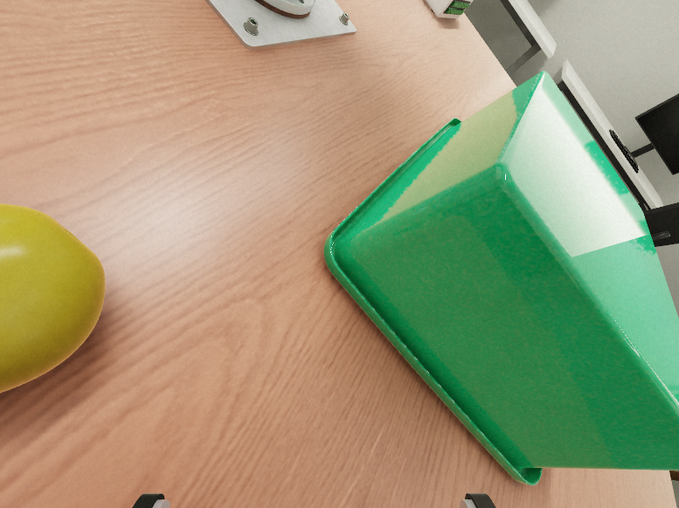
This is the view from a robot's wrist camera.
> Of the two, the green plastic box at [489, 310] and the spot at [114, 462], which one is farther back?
the green plastic box at [489, 310]
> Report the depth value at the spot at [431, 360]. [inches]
approximately 9.1 in
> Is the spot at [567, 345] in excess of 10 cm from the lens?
yes
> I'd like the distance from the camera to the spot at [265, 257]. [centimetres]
approximately 19.3 cm
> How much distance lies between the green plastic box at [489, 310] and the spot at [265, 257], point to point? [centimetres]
approximately 15.6 cm
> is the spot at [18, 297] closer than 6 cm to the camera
no
